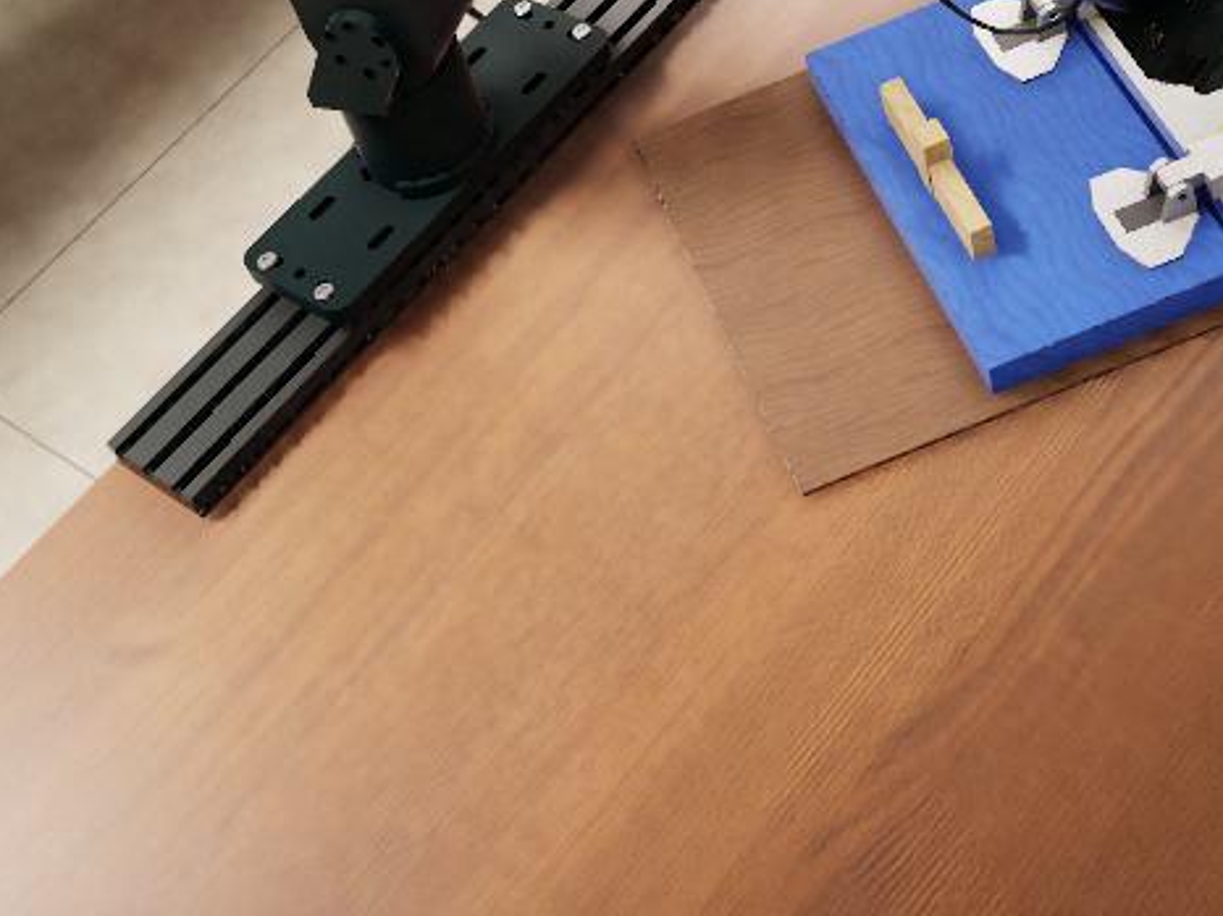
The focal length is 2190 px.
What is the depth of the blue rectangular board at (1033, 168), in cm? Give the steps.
True size ≈ 11.7 cm
Opposite edges: (905, 243), (1134, 110)
Apparent size = sqrt((1134 - 905)^2 + (243 - 110)^2) = 265 px
Distance = focal length * true size / apparent size = 2190 * 11.7 / 265 = 96.7 cm
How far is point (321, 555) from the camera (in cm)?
93.1
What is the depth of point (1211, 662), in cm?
79.8
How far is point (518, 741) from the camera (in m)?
0.85
